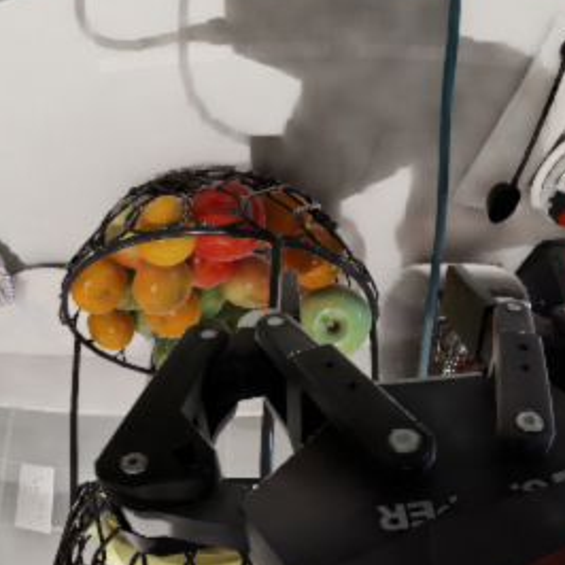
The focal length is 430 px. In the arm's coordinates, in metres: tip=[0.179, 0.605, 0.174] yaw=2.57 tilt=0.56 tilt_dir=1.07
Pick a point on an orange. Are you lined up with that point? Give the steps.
Orange: pixel (170, 294)
Where the gripper would land: (315, 53)
Gap right in the image: about -0.125 m
Gap up in the image: about -0.141 m
Image right, in the arm's axes = (cos(yaw), sin(yaw)) = (cos(2.57), sin(2.57)) = (-0.841, 0.541)
Image up, in the arm's axes = (-sin(yaw), cos(yaw)) = (-0.541, -0.841)
Move = gap right * image right + gap up * image up = -0.125 * (-0.841, 0.541) + (-0.141) * (-0.541, -0.841) = (0.181, 0.051) m
New position = tip + move = (0.179, 0.605) + (0.181, 0.051) = (0.360, 0.656) m
Distance to move = sqrt(0.181^2 + 0.051^2) = 0.188 m
Lined up (within 0.02 m)? 0.188 >= 0.02, so no
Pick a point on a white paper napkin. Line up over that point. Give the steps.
White paper napkin: pixel (472, 192)
Where the gripper would land: (315, 53)
Gap right in the image: about 0.170 m
Gap up in the image: about -0.153 m
Image right, in the arm's axes = (cos(yaw), sin(yaw)) = (cos(2.57), sin(2.57)) = (-0.841, 0.541)
Image up, in the arm's axes = (-sin(yaw), cos(yaw)) = (-0.541, -0.841)
Move = gap right * image right + gap up * image up = 0.170 * (-0.841, 0.541) + (-0.153) * (-0.541, -0.841) = (-0.060, 0.221) m
New position = tip + move = (0.179, 0.605) + (-0.060, 0.221) = (0.119, 0.826) m
Distance to move = sqrt((-0.060)^2 + 0.221^2) = 0.229 m
Lined up to begin with (within 0.02 m)? 0.229 >= 0.02, so no
